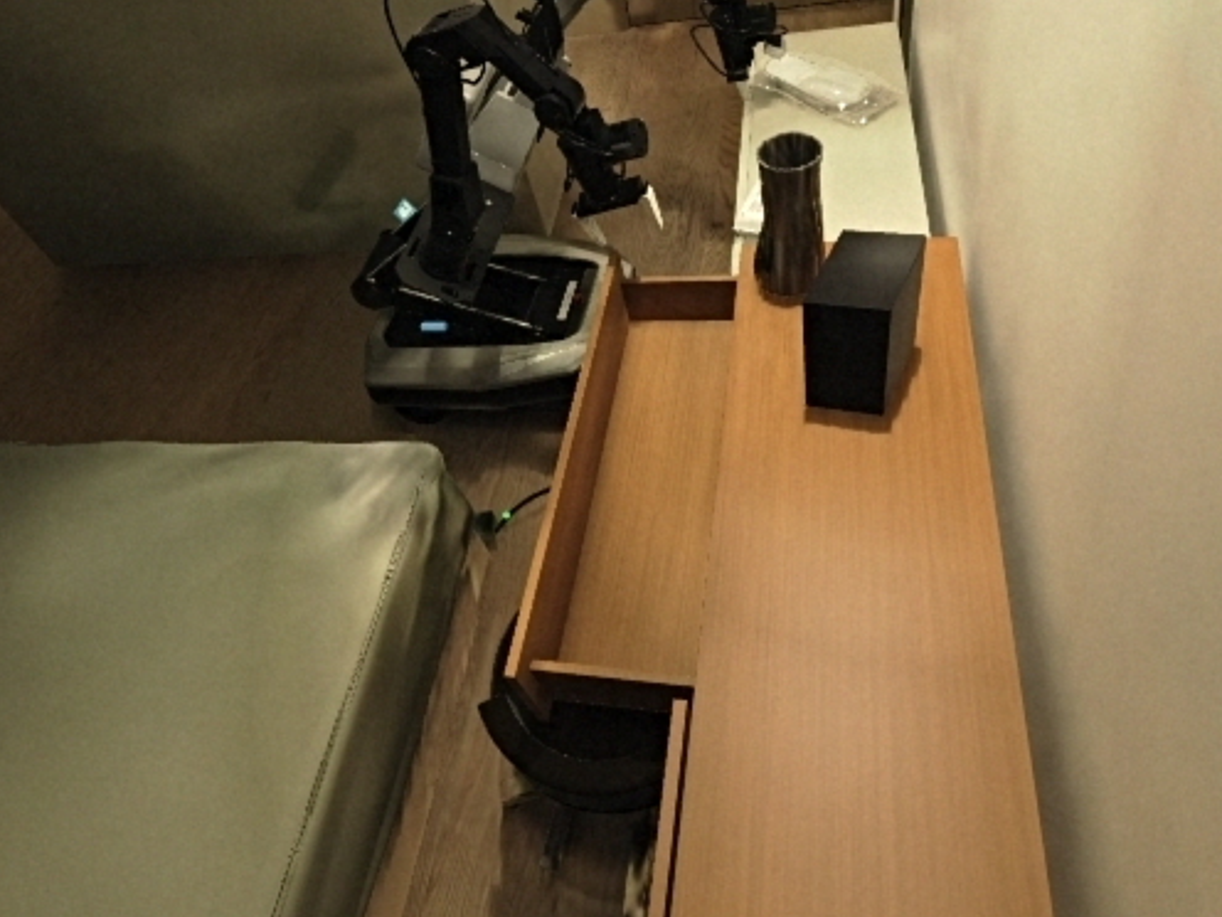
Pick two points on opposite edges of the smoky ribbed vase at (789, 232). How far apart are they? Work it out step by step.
Actual span ≈ 23.3 cm
Endpoints: (789, 130), (789, 295)
Span in pixels = 295 − 130 = 165 px
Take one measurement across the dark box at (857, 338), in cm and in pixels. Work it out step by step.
Actual span ≈ 22.6 cm
Endpoints: (849, 411), (869, 232)
Span in pixels = √((869 − 849)² + (411 − 232)²) = 180 px
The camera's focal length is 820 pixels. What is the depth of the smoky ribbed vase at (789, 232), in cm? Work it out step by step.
Depth = focal length × actual span / span in pixels = 820 × 23.3 / 165 = 115.8 cm
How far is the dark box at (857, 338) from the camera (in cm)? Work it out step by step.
Depth = focal length × actual span / span in pixels = 820 × 22.6 / 180 = 103.0 cm
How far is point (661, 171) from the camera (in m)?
2.673
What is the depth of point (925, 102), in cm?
170.8
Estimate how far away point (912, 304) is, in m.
1.008
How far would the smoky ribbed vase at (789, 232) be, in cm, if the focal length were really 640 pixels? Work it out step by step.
Depth = focal length × actual span / span in pixels = 640 × 23.3 / 165 = 90.4 cm
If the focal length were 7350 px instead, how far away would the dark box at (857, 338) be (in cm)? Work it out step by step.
Depth = focal length × actual span / span in pixels = 7350 × 22.6 / 180 = 922.8 cm
